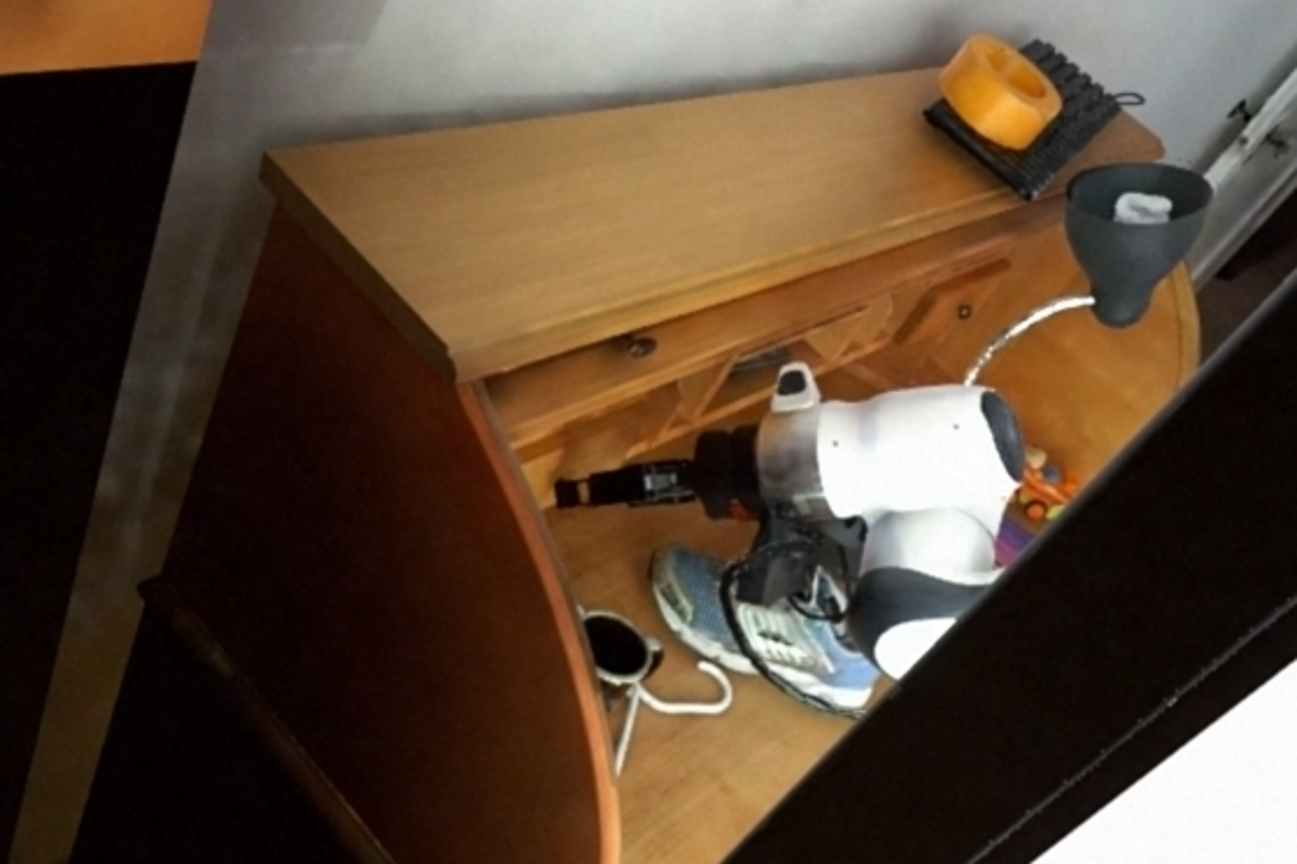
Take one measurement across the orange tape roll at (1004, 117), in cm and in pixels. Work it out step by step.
Real span ≈ 11.5 cm
Edges: (957, 55), (1042, 130)
Apparent span = √((1042 - 957)² + (130 - 55)²) = 113 px
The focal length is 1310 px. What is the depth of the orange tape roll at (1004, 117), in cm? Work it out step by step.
Depth = focal length · real span / apparent span = 1310 · 11.5 / 113 = 133.3 cm
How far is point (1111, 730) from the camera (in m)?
0.538
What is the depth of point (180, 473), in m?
1.100
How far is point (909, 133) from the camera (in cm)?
130.7
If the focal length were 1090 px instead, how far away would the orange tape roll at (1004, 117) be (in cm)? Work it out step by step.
Depth = focal length · real span / apparent span = 1090 · 11.5 / 113 = 110.9 cm
